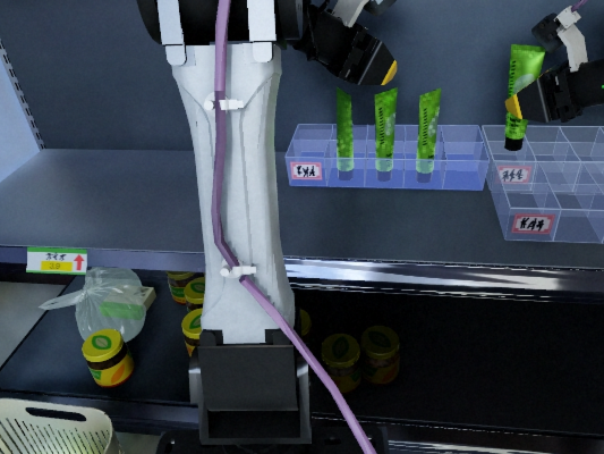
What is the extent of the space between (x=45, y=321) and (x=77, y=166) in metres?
0.33

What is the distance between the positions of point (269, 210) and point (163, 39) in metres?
0.12

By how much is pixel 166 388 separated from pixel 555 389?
65.0 centimetres

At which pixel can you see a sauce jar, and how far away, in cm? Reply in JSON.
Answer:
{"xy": [110, 349], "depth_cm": 82.1}

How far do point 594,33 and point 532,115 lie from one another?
20.8 cm

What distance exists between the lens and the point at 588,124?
799 mm

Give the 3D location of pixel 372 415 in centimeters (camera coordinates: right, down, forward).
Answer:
(11.2, 29.9, 76.9)

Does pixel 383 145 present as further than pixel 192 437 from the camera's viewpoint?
Yes

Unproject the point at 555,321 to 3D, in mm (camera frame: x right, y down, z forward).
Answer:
(477, 178, 895)

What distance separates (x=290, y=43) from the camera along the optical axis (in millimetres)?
597

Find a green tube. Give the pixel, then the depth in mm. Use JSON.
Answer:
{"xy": [383, 101], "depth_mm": 727}

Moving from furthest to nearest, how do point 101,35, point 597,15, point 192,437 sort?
point 101,35, point 597,15, point 192,437

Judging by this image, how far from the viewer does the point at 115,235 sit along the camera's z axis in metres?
0.73

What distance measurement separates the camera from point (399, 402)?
78.5cm

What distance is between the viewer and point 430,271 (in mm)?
631

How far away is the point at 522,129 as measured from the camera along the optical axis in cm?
69.5

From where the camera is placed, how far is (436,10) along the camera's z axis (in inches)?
29.05

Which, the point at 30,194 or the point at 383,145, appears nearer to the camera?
the point at 383,145

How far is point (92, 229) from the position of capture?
0.75 meters
